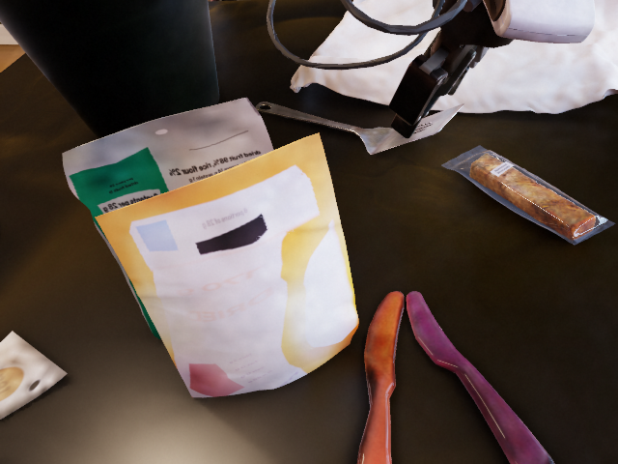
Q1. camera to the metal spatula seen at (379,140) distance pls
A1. Approximately 69.5 centimeters

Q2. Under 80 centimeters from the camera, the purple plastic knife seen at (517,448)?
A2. Yep

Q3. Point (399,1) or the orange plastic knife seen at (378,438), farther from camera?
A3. Point (399,1)

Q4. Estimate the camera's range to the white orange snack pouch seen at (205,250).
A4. Approximately 40.3 centimeters

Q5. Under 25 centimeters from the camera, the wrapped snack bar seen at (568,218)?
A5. Nope

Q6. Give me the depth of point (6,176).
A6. Approximately 80.7 centimeters

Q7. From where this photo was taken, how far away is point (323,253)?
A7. Approximately 42.9 centimeters

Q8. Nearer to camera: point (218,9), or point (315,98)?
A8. Point (315,98)

